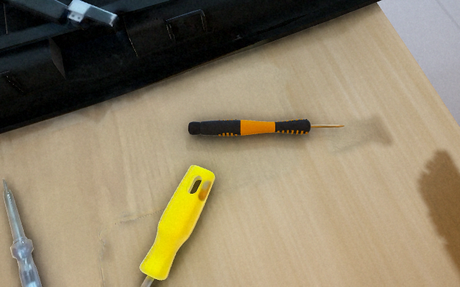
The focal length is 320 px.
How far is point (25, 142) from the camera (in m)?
0.290
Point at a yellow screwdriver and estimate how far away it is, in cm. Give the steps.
Location: (168, 237)
Opposite edges: (159, 220), (189, 235)
Size in the image = √((189 − 159)² + (235 − 220)²) = 34 px
Actual size ≈ 2.5 cm
Depth = focal length × actual size ÷ size in the image = 320 × 2.5 ÷ 34 = 23.5 cm
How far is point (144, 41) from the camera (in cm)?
28.2
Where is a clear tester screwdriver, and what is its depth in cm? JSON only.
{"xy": [18, 250], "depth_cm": 24.2}
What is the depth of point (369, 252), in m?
0.241
